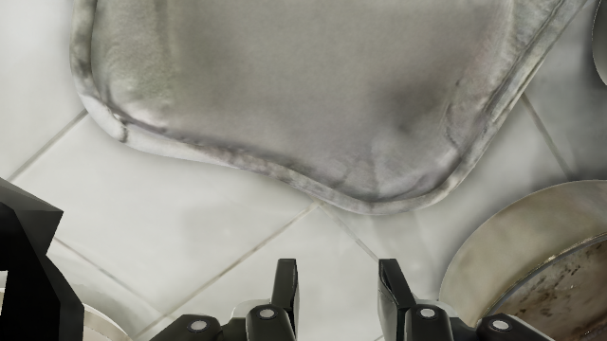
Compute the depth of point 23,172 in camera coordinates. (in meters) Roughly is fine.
0.23
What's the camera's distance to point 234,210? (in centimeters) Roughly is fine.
26
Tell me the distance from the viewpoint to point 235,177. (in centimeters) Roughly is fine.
25
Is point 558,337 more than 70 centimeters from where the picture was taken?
Nope.
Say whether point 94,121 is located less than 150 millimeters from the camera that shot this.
Nope.
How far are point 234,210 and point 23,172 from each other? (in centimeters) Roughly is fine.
10
